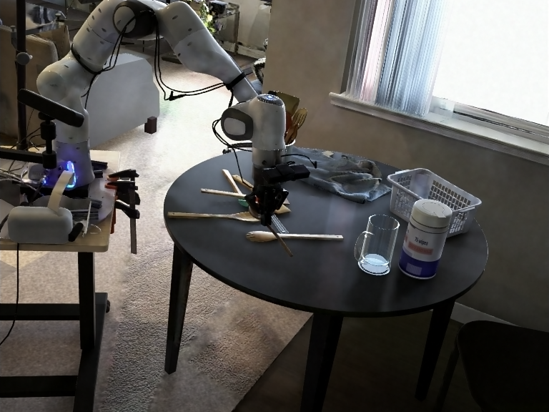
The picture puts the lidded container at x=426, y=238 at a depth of 185 cm.
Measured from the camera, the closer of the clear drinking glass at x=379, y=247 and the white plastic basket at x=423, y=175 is the clear drinking glass.
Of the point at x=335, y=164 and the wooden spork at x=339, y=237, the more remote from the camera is the point at x=335, y=164.
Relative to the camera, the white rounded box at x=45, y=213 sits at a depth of 184 cm.
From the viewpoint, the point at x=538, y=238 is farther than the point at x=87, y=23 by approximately 86 cm.
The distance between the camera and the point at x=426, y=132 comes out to 278 cm.
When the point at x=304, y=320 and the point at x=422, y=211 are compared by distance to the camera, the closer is the point at x=422, y=211.
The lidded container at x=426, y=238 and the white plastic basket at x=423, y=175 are 52 cm apart.
